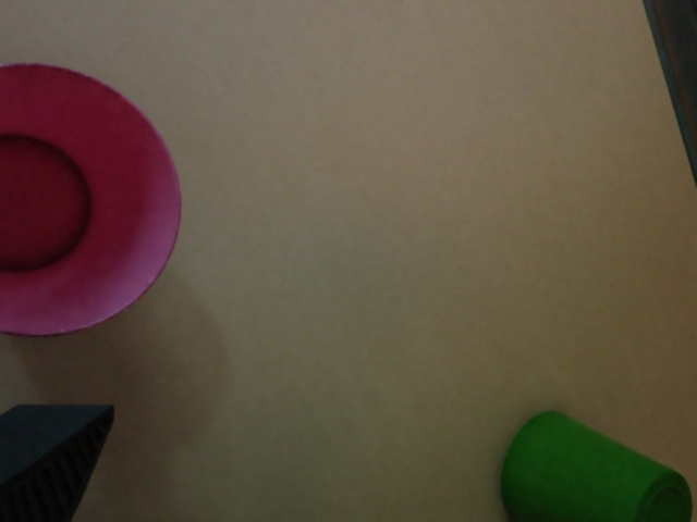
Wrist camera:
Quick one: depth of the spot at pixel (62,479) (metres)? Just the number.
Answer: 0.155
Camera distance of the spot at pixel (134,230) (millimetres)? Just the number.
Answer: 230
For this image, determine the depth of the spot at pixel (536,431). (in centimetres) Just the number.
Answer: 40.3
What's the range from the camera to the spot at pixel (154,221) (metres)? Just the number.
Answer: 0.219
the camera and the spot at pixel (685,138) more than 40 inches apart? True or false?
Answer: false
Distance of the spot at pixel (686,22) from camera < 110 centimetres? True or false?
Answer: true
